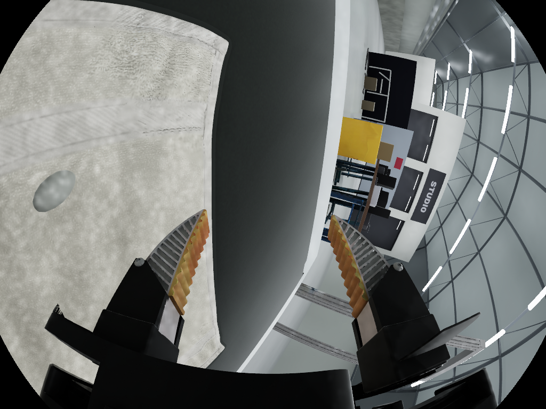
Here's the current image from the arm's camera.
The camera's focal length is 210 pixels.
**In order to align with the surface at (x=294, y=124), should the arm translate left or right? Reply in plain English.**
From the hand's current position, the surface at (x=294, y=124) is to the right.

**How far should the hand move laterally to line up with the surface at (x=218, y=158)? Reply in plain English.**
To line the gripper up with the surface at (x=218, y=158), it needs to move 0.049 m left.

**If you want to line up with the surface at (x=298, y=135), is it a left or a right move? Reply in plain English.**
To center on the surface at (x=298, y=135), the arm must translate right.

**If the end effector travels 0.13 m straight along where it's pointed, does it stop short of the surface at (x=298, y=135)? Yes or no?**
yes

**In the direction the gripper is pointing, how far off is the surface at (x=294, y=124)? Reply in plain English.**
Looking down the gripper's axis, the fingertips are behind the surface at (x=294, y=124) by 0.249 m.

